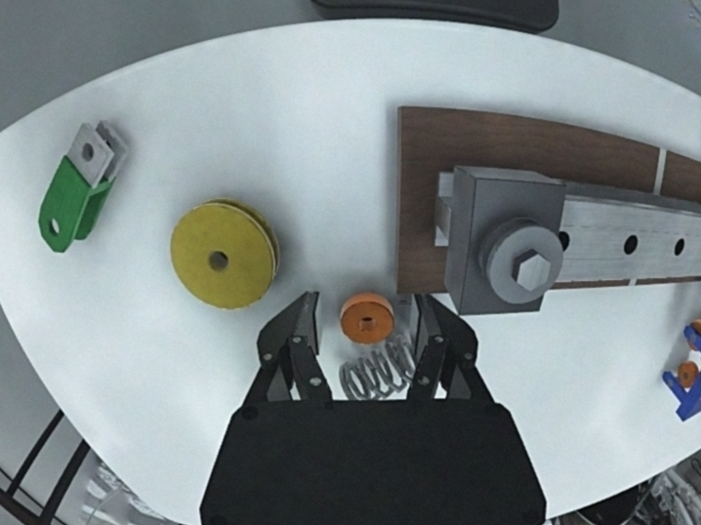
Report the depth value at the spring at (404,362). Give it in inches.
~6.2 inches

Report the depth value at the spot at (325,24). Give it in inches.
~4.6 inches

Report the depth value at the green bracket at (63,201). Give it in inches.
~5.0 inches

